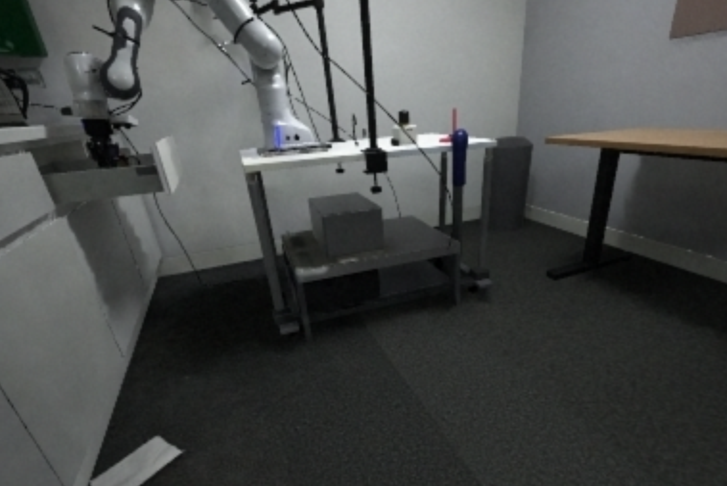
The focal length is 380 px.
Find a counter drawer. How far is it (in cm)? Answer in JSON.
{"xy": [64, 185], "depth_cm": 113.5}
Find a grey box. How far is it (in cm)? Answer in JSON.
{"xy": [338, 219], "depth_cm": 157.1}
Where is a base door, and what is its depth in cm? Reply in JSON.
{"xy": [64, 381], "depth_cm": 94.4}
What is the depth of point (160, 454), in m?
1.11
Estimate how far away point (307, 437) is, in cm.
115.8
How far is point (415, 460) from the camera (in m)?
1.06
